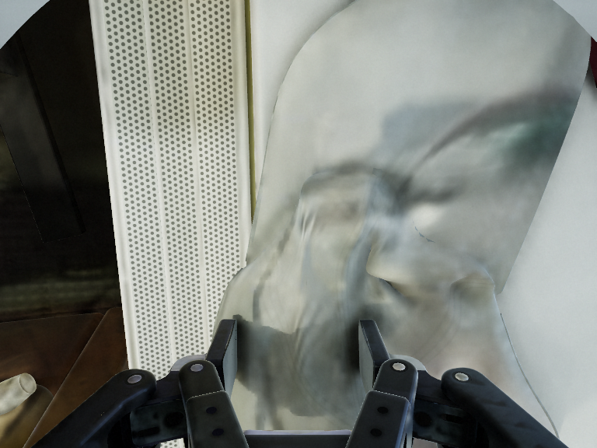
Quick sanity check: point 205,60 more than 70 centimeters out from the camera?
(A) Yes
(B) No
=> B
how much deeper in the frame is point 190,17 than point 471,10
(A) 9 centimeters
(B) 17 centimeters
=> B
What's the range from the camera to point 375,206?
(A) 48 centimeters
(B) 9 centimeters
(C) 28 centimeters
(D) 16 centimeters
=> D
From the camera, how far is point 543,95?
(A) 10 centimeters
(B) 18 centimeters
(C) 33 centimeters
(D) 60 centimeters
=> B
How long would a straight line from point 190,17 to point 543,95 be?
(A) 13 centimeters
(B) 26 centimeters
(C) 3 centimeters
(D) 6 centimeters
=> B
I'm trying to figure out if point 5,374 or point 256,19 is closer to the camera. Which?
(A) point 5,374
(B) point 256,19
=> B
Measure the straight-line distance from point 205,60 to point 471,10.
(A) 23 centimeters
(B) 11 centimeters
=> A
